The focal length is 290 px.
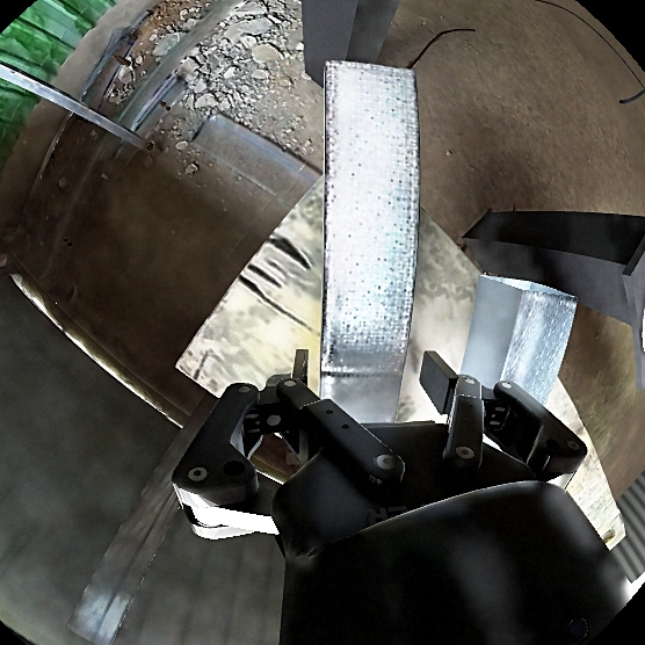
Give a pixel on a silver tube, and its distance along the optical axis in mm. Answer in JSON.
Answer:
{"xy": [385, 207], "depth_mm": 139}

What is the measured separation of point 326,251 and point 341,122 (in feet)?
0.228

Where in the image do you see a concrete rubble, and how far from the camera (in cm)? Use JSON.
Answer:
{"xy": [232, 38], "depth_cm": 48.1}

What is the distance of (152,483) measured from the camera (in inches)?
15.17

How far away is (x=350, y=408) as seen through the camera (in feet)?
0.572

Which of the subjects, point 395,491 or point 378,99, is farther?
point 378,99

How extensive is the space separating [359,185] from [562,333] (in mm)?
149

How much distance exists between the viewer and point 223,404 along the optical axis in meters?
0.100

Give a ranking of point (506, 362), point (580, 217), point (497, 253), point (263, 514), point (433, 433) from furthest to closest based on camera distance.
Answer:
1. point (497, 253)
2. point (580, 217)
3. point (506, 362)
4. point (433, 433)
5. point (263, 514)

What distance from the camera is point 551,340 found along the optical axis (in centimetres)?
13.9

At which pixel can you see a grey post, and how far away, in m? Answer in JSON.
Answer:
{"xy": [121, 574], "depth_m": 0.238}

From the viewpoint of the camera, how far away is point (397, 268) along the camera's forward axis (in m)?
0.149

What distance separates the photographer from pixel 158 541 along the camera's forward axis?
31.8cm

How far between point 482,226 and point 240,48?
0.772 metres

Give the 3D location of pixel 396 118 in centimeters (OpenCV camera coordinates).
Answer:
(4.0, -10.6, 12.4)

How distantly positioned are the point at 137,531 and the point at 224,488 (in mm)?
458

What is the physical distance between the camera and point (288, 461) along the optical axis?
0.887 m

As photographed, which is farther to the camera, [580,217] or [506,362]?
[580,217]

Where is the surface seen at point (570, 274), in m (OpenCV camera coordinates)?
(0.407, -0.080, 0.354)

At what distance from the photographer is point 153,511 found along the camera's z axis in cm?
35.1
